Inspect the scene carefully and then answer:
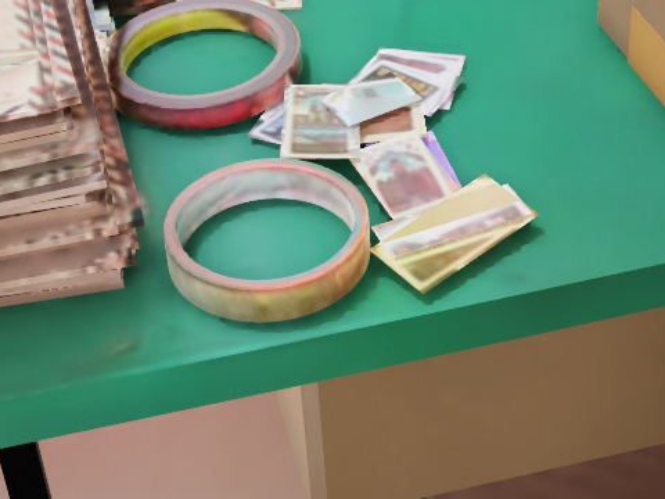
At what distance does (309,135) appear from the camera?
74.7 centimetres

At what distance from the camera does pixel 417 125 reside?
753 millimetres

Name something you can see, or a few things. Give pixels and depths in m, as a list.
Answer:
- thin tape ring (326, 276): 0.664 m

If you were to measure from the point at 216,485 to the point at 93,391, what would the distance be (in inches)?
36.34

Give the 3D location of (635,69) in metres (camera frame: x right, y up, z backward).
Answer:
(0.146, 0.086, -0.790)

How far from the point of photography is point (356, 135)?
0.75m

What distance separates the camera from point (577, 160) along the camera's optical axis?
0.74 meters

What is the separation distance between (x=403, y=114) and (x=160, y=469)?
2.904ft

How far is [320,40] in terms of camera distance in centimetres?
82.7

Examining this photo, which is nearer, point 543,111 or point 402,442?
point 543,111

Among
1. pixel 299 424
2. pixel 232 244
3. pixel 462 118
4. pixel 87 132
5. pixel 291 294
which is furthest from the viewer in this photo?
pixel 299 424

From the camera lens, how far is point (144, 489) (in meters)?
1.56

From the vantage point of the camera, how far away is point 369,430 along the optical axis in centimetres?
146.0

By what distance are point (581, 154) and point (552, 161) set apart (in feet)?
0.05

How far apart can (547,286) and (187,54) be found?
0.802 ft

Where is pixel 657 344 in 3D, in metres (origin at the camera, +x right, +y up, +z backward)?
(0.292, -0.085, -1.479)

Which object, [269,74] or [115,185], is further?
[269,74]

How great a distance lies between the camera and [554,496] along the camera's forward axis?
1528 mm
